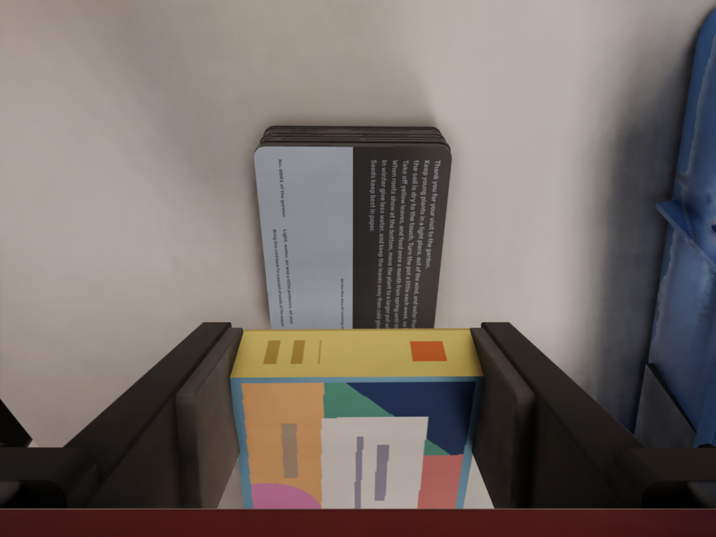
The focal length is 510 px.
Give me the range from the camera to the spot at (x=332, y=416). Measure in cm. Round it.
11 cm

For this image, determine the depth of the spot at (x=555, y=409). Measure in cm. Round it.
8 cm

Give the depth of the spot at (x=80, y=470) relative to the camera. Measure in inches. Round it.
2 in

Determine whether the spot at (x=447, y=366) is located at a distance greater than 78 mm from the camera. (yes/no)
yes

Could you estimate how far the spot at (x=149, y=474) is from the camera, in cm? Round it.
7 cm

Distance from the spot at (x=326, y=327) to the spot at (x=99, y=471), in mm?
112 mm

